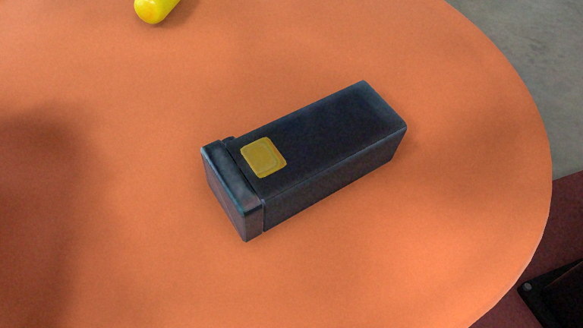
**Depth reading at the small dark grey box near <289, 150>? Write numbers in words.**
One hundred thirty-three millimetres

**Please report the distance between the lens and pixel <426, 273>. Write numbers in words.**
One hundred forty-two millimetres

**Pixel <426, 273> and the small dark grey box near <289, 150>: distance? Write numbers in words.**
Sixty-six millimetres

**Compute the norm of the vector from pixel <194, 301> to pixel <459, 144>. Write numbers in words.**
One hundred twenty-four millimetres

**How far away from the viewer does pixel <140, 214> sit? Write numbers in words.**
One hundred forty-three millimetres

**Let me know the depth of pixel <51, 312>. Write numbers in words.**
One hundred twenty-nine millimetres

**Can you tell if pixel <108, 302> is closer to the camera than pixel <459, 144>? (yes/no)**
Yes

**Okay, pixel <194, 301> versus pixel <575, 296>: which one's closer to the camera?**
Pixel <194, 301>

